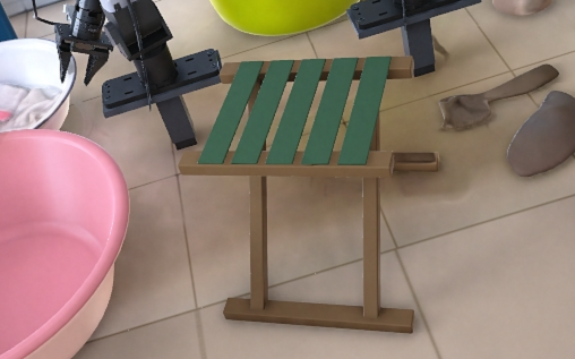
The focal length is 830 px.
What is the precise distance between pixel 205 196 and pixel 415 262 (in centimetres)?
38.1

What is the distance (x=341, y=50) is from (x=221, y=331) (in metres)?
0.644

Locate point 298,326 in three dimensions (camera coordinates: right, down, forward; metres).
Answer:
(0.015, 0.202, 1.146)

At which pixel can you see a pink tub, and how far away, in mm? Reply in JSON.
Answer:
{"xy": [8, 239], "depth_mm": 1398}

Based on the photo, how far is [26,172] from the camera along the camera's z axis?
1.364m

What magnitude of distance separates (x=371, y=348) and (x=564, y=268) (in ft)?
0.912

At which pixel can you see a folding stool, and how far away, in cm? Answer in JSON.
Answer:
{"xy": [365, 148], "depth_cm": 96.8}

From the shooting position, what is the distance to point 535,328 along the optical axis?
1.063 m

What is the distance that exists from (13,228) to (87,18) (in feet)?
1.288

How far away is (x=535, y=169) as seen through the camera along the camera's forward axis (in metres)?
1.238

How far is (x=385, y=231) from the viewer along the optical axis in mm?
1233

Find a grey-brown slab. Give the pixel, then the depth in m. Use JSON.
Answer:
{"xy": [537, 138], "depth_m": 1.265}

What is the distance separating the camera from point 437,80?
4.762ft

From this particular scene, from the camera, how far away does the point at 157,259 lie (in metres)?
1.294

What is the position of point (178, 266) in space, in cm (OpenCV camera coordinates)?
(-16.7, 13.4, 127.4)

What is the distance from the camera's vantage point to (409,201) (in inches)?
49.83

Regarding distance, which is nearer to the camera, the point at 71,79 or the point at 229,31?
the point at 71,79

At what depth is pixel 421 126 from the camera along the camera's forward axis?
1.378m

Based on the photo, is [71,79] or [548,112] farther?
[71,79]

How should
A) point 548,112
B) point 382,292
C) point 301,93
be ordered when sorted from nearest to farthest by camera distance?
point 301,93, point 382,292, point 548,112
